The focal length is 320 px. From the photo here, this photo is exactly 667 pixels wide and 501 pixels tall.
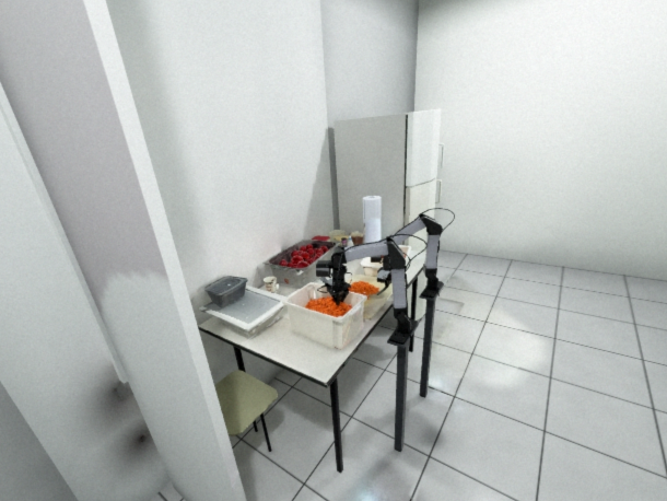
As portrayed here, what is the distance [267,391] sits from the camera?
1.698m

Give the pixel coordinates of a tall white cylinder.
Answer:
(371, 204)

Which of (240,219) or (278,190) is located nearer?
(240,219)

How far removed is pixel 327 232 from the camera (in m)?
2.801

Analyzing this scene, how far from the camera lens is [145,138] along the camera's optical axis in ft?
4.513

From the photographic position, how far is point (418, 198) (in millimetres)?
2494

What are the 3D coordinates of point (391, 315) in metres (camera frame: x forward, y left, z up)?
(2.859, -0.509, -0.589)

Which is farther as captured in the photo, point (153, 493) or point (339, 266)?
point (153, 493)

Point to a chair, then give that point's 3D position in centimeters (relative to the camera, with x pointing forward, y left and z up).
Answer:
[243,409], at (158.3, 47.0, -83.4)

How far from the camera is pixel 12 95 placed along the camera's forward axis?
0.899 metres

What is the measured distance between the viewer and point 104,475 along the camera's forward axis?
135.4cm

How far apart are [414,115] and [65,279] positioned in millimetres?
2146

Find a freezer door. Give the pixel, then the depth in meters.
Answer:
(422, 129), 2.334 meters

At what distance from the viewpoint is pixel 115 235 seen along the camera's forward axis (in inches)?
32.78

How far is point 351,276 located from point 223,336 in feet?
3.049

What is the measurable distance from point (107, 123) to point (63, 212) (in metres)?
0.588

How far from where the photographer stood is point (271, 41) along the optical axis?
1.959m

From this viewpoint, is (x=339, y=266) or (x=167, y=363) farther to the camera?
(x=339, y=266)

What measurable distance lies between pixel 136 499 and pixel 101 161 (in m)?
1.769

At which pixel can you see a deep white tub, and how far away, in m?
(305,322), 1.502 m

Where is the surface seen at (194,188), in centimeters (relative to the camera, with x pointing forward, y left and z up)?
(161.1, 71.5, 30.9)
